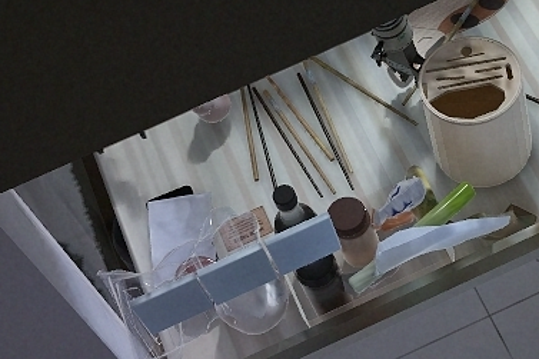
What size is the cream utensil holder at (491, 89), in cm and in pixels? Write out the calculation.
Actual size ~ 24.0 cm
Edge pixels: (461, 37), (491, 185)
Apparent size = sqrt((491 - 461)**2 + (185 - 37)**2) = 151 px
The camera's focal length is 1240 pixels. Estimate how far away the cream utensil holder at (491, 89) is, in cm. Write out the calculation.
Distance = focal length * actual size / apparent size = 1240 * 24.0 / 151 = 197.1 cm
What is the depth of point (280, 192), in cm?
168.6
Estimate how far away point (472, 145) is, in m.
1.81
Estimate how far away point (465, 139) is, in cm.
180.2
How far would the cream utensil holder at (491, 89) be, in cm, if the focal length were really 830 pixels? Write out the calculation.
Distance = focal length * actual size / apparent size = 830 * 24.0 / 151 = 131.9 cm
